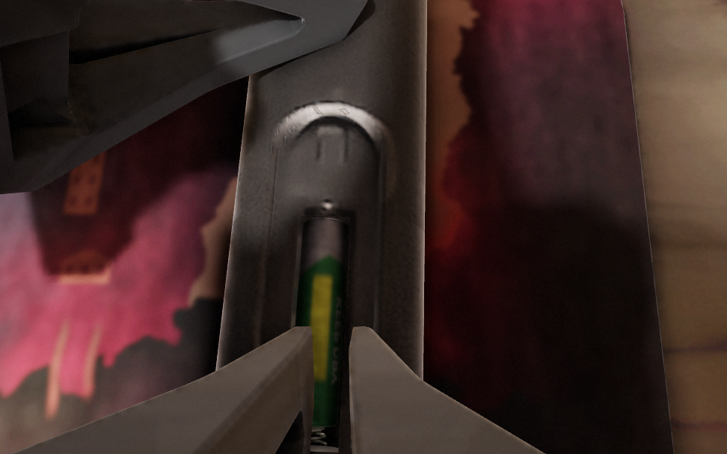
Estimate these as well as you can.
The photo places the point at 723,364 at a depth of 5.2 inches.
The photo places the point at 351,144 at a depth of 4.8 inches.
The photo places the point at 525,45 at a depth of 6.0 inches.
